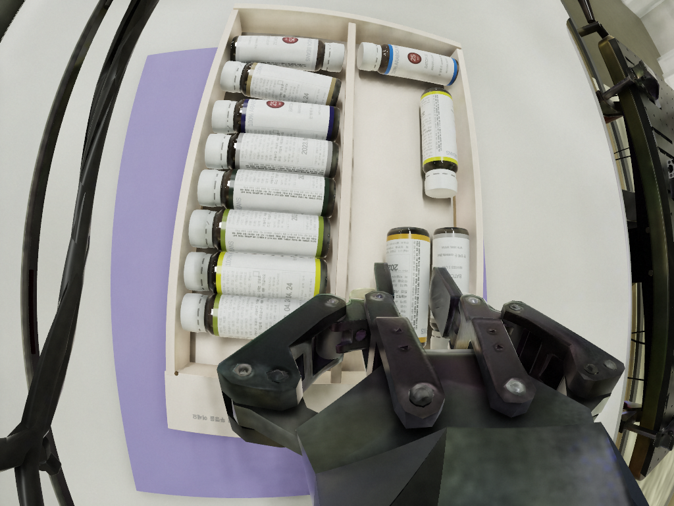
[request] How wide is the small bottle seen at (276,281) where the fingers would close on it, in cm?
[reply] 2.3 centimeters
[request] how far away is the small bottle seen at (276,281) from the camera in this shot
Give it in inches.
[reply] 6.5 inches
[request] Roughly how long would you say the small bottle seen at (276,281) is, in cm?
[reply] 6.3 centimeters
